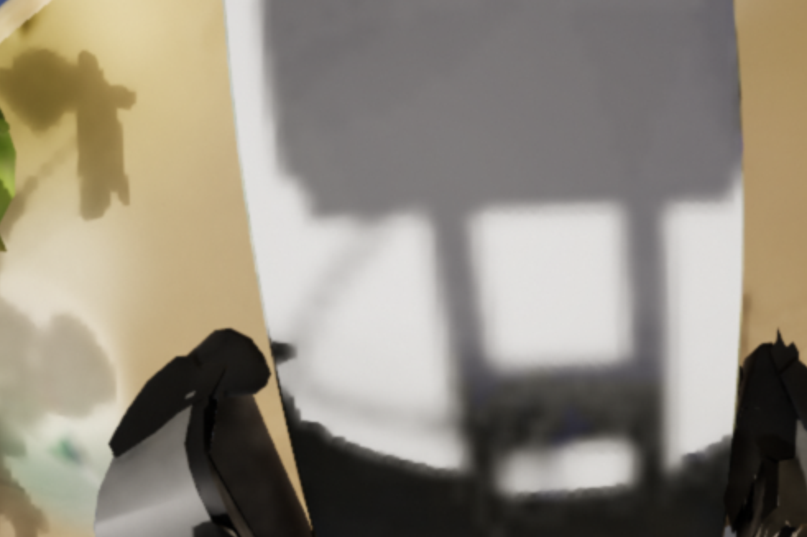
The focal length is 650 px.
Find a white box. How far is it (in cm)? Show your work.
Pixel: (548, 362)
Opposite edges: (271, 354), (742, 315)
Apparent size = sqrt((742 - 271)**2 + (354 - 315)**2) = 473 px
True size ~ 7.5 cm
Distance = focal length * true size / apparent size = 650 * 7.5 / 473 = 10.3 cm
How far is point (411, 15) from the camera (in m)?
0.085
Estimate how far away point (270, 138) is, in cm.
9.1
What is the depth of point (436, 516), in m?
0.109
